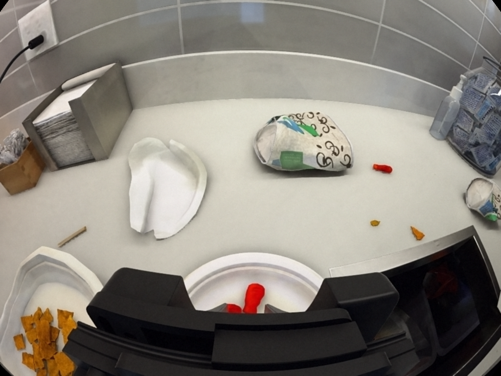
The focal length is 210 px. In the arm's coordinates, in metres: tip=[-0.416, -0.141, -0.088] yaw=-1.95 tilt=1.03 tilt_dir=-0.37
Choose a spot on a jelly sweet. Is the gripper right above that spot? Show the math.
Jelly sweet: pixel (254, 298)
Spot straight below the gripper: (246, 309)
Offset right in the image ≈ 0.007 m
Offset up in the image ≈ 0.009 m
Image right, in the arm's axes = (cos(yaw), sin(yaw)) = (cos(-1.95), sin(-1.95)) = (-0.370, -0.929)
Image up, in the arm's axes = (-sin(yaw), cos(yaw)) = (0.929, -0.370)
Move = offset right · image right + offset up · image up = 0.007 · (-0.370, -0.929) + 0.009 · (0.929, -0.370) = (0.006, -0.010) m
Goal = tip + move = (-0.416, -0.141) + (0.006, -0.010) = (-0.410, -0.151) m
Length of the move = √(0.006² + (-0.010)²) = 0.012 m
Lined up (within 0.02 m)? 0.012 < 0.02, so yes
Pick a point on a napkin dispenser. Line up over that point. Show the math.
Napkin dispenser: pixel (109, 93)
Spot straight below the gripper: (246, 309)
Offset right in the image ≈ -0.237 m
Offset up in the image ≈ 0.270 m
Image right, in the arm's axes = (cos(yaw), sin(yaw)) = (cos(-1.95), sin(-1.95)) = (-0.370, -0.929)
Image up, in the arm's axes = (-sin(yaw), cos(yaw)) = (0.929, -0.370)
Move = offset right · image right + offset up · image up = -0.237 · (-0.370, -0.929) + 0.270 · (0.929, -0.370) = (0.339, 0.120) m
Goal = tip + move = (-0.416, -0.141) + (0.339, 0.120) = (-0.077, -0.021) m
Length of the move = √(0.339² + 0.120²) = 0.360 m
Lined up before the move (within 0.02 m)? 0.360 ≥ 0.02, so no
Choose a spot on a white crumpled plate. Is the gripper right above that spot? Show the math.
White crumpled plate: pixel (163, 203)
Spot straight below the gripper: (246, 309)
Offset right in the image ≈ -0.095 m
Offset up in the image ≈ 0.107 m
Image right, in the arm's axes = (cos(yaw), sin(yaw)) = (cos(-1.95), sin(-1.95)) = (-0.370, -0.929)
Image up, in the arm's axes = (-sin(yaw), cos(yaw)) = (0.929, -0.370)
Move = offset right · image right + offset up · image up = -0.095 · (-0.370, -0.929) + 0.107 · (0.929, -0.370) = (0.135, 0.049) m
Goal = tip + move = (-0.416, -0.141) + (0.135, 0.049) = (-0.281, -0.092) m
Length of the move = √(0.135² + 0.049²) = 0.144 m
Lined up (within 0.02 m)? 0.144 ≥ 0.02, so no
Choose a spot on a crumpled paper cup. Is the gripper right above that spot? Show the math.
Crumpled paper cup: pixel (478, 196)
Spot straight below the gripper: (246, 309)
Offset right in the image ≈ 0.393 m
Offset up in the image ≈ 0.107 m
Image right, in the arm's axes = (cos(yaw), sin(yaw)) = (cos(-1.95), sin(-1.95)) = (-0.370, -0.929)
Image up, in the arm's axes = (-sin(yaw), cos(yaw)) = (0.929, -0.370)
Move = offset right · image right + offset up · image up = 0.393 · (-0.370, -0.929) + 0.107 · (0.929, -0.370) = (-0.046, -0.405) m
Goal = tip + move = (-0.416, -0.141) + (-0.046, -0.405) = (-0.462, -0.546) m
Length of the move = √((-0.046)² + (-0.405)²) = 0.408 m
Lined up (within 0.02 m)? 0.408 ≥ 0.02, so no
